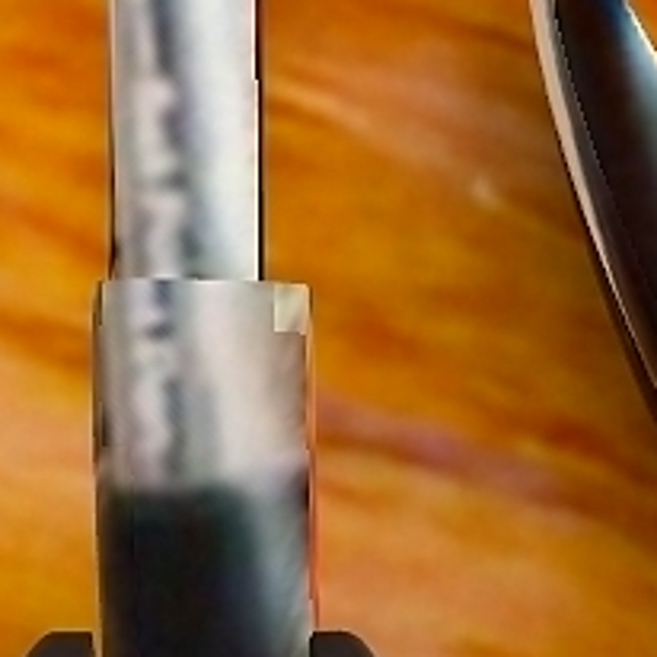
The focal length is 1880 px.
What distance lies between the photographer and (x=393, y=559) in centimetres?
17.0

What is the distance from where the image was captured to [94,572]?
0.552 feet

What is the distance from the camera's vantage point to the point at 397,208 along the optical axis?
17.1 cm

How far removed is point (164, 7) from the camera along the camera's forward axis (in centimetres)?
11.3

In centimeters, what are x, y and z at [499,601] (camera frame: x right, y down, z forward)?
(1.5, 2.5, 17.1)

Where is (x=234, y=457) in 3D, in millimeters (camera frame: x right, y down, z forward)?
(-5, 7, 109)

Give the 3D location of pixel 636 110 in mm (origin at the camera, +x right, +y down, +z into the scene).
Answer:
(24, -17, 147)

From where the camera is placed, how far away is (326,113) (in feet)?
0.560

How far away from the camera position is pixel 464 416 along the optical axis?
0.560 feet

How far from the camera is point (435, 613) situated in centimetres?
17.0

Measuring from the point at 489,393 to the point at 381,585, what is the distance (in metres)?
0.020

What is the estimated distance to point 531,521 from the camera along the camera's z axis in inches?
6.73

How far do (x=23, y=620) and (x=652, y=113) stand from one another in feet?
0.233

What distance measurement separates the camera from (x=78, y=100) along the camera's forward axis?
0.169m
